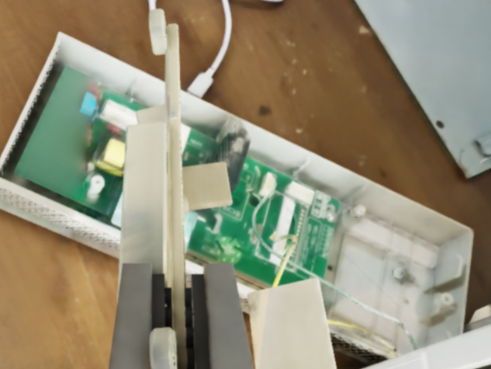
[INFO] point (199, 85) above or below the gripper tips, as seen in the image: above
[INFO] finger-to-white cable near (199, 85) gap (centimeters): 33.6
